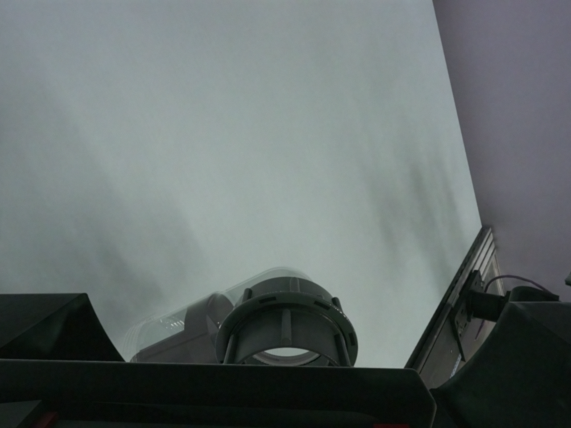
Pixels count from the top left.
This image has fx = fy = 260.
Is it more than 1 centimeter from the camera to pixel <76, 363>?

Yes

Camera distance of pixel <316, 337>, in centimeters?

10.3 centimeters

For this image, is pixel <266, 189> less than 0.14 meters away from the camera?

No

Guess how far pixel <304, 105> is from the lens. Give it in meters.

0.329 meters

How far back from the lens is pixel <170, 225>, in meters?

0.223 meters

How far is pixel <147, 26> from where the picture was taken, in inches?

8.7 inches

